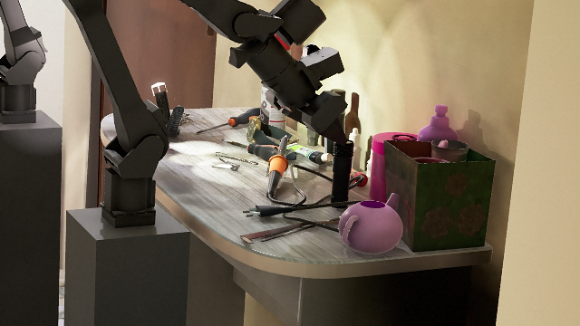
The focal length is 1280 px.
1. What's the camera's distance to the soldering iron seen at (275, 176), in feet? Return JSON.
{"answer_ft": 6.7}
2. Using depth, how far is the soldering iron seen at (275, 176) from point (358, 244), in feet? Return JSON.
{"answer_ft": 1.0}
3. How far is point (317, 109) from where the picture was taken, in feet? Return JSON.
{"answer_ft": 6.0}
4. Estimate the distance between the camera and point (358, 244). Answer in feet. Return JSON.
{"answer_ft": 5.8}
5. Checking: how far is the black power cord seen at (263, 209) from my camera right now, in feet? Return JSON.
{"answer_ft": 6.2}
6. Work out whether point (414, 302) or point (352, 94) is the more distant one. Return JSON.
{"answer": "point (352, 94)"}
